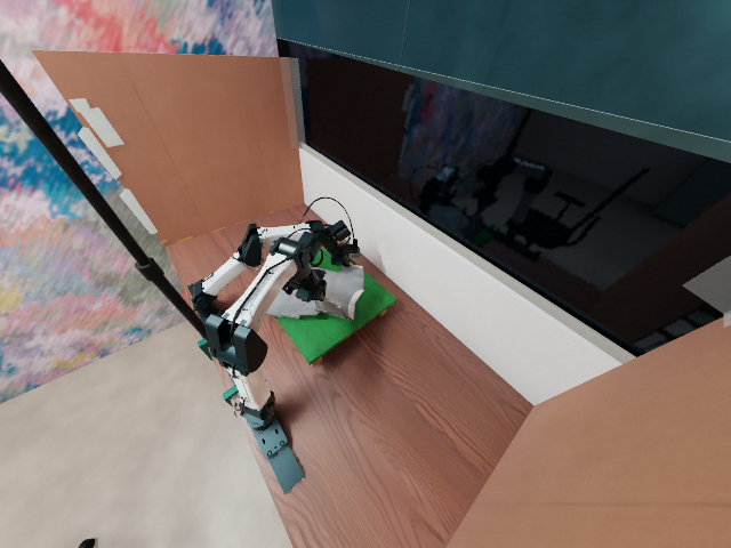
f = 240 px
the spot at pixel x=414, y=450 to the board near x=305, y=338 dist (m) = 0.499
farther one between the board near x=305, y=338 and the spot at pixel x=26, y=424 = spot at pixel x=26, y=424
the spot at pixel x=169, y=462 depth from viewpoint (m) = 1.225
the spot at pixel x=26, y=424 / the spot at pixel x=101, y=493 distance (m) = 0.635
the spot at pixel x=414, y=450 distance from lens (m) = 0.743
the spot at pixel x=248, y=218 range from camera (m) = 1.466
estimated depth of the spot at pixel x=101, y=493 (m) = 1.129
